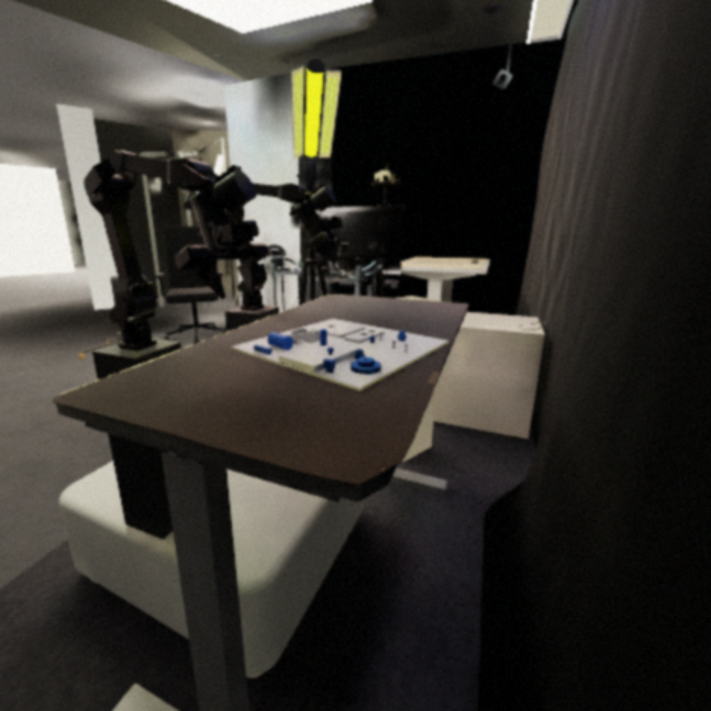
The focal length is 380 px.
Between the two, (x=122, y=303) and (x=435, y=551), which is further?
(x=435, y=551)

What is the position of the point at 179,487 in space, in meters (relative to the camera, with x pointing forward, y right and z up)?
(0.565, -0.268, -0.198)

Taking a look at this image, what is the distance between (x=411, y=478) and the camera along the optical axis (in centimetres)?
174.7

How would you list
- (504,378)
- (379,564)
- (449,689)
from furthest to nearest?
(504,378), (379,564), (449,689)

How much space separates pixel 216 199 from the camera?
26.67 inches

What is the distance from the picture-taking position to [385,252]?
2.319 metres

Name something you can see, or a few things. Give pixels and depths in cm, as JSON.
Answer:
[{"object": "light stand", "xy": [325, 144], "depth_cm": 125.2}, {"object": "white task board", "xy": [393, 350], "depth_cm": 87.7}]

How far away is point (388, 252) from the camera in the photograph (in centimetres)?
231.1

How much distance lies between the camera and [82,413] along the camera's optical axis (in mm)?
588

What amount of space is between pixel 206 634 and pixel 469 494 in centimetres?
130.2

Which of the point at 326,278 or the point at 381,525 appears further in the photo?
the point at 326,278

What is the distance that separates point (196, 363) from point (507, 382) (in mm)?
1699

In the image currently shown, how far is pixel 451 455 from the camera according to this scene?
1.993 metres

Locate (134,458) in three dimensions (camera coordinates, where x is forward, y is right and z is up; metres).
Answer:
(0.926, -0.560, -0.256)

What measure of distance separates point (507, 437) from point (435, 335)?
140.4cm

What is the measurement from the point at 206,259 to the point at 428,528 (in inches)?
52.06

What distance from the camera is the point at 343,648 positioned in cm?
108.5

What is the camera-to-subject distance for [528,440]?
2.157m
